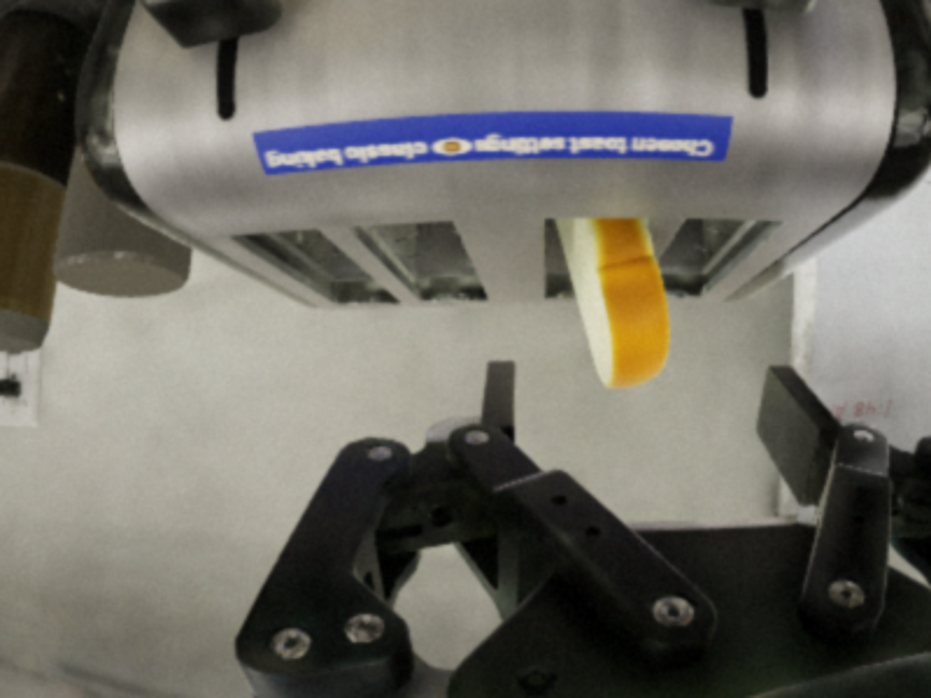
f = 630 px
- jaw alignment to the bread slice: Right 8 mm and up 4 mm
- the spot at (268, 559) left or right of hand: Left
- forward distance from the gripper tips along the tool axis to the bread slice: 44 mm
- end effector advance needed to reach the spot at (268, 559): 184 mm
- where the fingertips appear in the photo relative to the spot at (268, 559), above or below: Above
